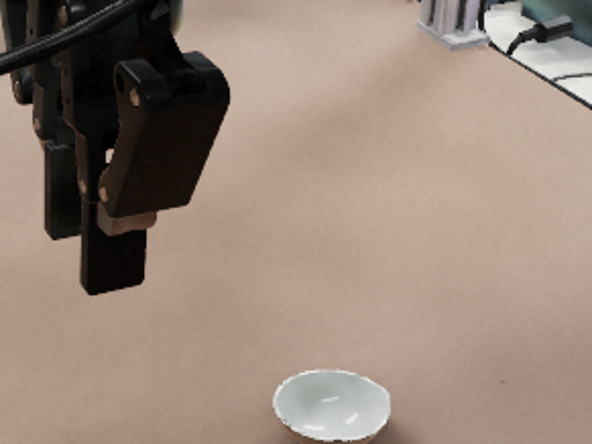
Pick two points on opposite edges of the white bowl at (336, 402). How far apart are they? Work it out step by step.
True size ≈ 6.5 cm
Edges: (276, 412), (390, 412)
Size in pixels = 390 - 276 = 114 px
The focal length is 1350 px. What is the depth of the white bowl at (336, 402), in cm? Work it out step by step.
Distance = focal length × true size / size in pixels = 1350 × 6.5 / 114 = 77.0 cm
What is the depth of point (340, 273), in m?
0.937
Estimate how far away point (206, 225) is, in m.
0.988
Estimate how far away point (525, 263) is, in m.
0.953
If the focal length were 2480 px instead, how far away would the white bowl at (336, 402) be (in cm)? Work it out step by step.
Distance = focal length × true size / size in pixels = 2480 × 6.5 / 114 = 141.4 cm
